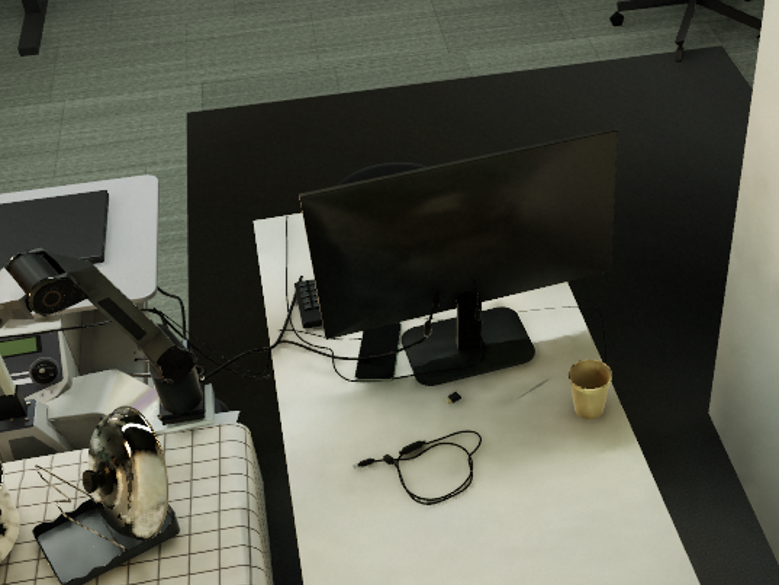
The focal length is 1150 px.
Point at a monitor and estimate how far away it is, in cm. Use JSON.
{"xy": [382, 273], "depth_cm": 198.4}
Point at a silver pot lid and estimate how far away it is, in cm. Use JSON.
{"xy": [128, 443], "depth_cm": 175.3}
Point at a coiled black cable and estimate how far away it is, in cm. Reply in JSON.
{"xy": [408, 450], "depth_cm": 197.1}
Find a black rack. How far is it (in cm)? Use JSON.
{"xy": [77, 553], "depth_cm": 183.1}
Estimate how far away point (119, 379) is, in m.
2.20
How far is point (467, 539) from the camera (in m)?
1.85
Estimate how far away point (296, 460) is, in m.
1.97
